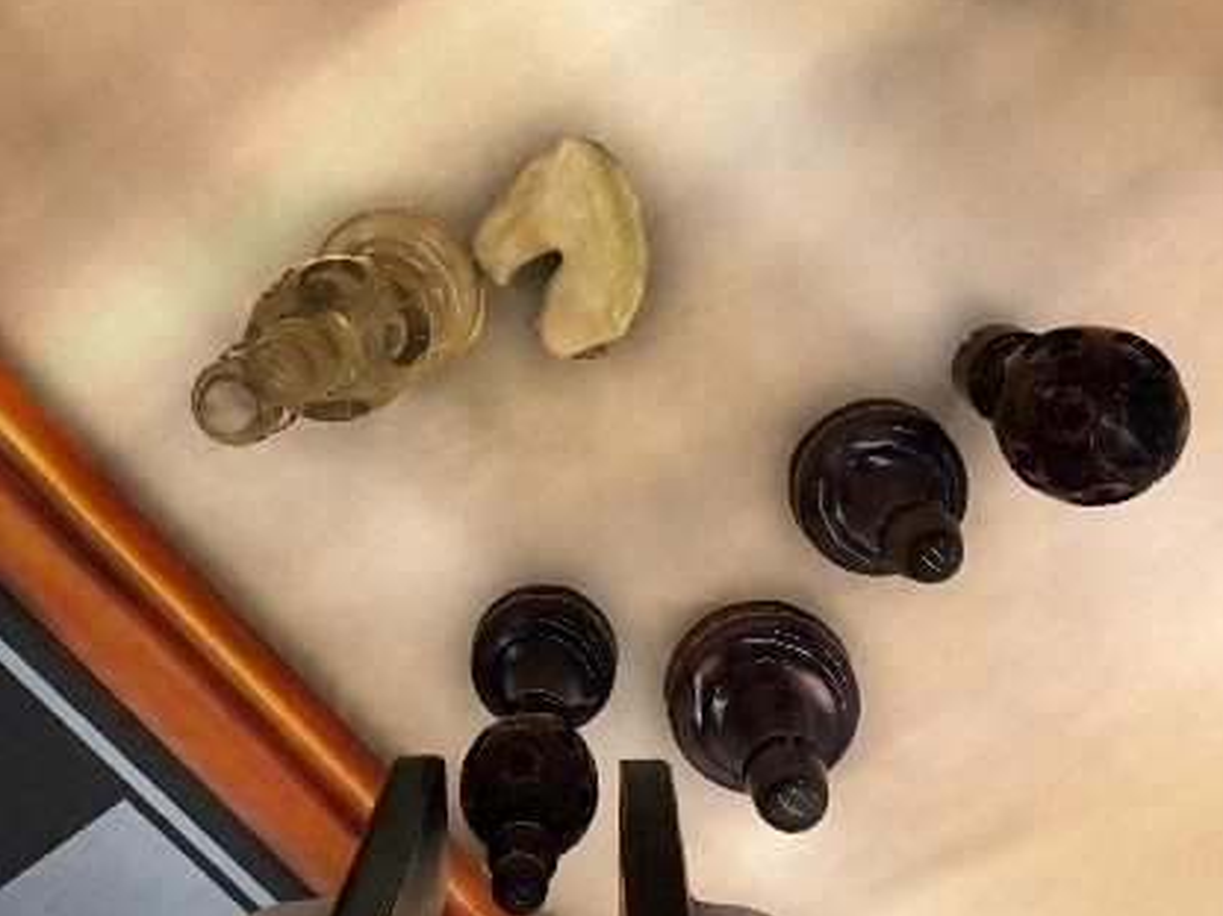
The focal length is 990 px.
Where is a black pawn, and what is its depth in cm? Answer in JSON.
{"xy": [776, 673], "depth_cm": 17.7}
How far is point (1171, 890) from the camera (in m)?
0.206
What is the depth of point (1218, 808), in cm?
20.0
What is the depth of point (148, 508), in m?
0.181
